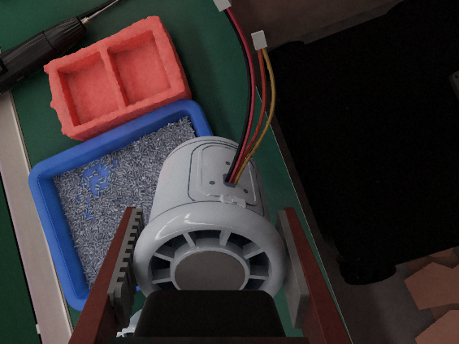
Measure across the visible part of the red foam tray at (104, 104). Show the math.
Physical span: about 15.7 cm
Edges: (50, 105), (177, 54)
Span in the image = sqrt((177 - 50)^2 + (105 - 54)^2) = 137 px
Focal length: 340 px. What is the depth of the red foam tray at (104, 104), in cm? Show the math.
Depth = focal length * physical span / span in the image = 340 * 15.7 / 137 = 39.0 cm
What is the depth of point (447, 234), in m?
0.740
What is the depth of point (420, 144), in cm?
76.8
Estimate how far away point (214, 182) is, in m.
0.126
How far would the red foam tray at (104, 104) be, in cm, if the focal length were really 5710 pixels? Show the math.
Depth = focal length * physical span / span in the image = 5710 * 15.7 / 137 = 654.4 cm
